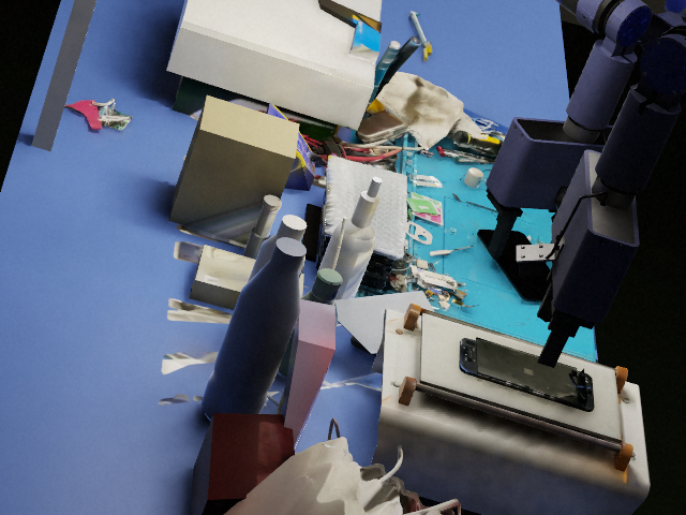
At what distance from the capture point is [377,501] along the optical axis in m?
1.961

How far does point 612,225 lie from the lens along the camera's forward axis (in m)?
1.966

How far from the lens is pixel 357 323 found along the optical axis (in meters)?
2.236

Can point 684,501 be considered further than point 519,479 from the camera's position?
Yes

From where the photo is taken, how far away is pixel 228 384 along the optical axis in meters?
2.066

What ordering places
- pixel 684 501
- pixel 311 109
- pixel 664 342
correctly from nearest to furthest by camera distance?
1. pixel 311 109
2. pixel 684 501
3. pixel 664 342

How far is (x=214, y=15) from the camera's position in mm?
2511

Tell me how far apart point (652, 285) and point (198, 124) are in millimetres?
1923

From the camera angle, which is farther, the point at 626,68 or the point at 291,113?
the point at 291,113

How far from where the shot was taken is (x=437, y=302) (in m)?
2.394

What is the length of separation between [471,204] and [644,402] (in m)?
1.288

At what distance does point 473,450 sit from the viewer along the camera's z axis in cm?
205.4

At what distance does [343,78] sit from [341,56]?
32 mm

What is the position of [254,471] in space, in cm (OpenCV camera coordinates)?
(-7.5, 18.1, 195.3)

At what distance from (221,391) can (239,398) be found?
18mm

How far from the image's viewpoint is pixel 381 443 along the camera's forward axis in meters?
2.055

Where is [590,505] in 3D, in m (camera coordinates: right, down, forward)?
(0.223, 0.224, 2.081)
